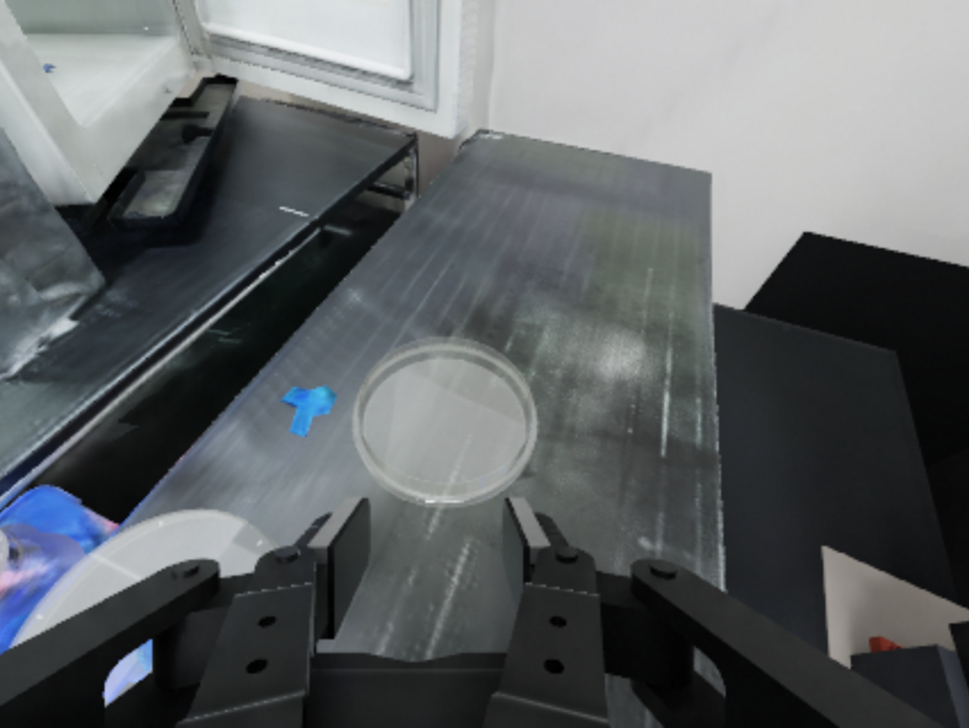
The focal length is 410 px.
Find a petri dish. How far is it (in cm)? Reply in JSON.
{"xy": [458, 422], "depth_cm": 21.5}
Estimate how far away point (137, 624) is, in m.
0.067
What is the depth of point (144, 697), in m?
0.076
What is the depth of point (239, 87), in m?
0.483
